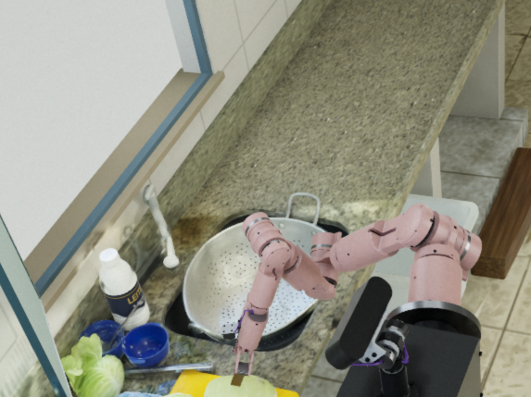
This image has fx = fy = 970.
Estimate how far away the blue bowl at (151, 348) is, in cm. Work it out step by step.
Real span ≈ 11.3 cm
Edge pixels: (122, 349), (168, 342)
Span in the image = √((168 - 122)² + (349 - 342)²) = 47 px
Distance = focal length · real span / span in the image = 970 · 11.3 / 47 = 233.2 cm
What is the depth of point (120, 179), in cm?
239.5
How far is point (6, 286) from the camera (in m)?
1.57
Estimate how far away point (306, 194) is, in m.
2.51
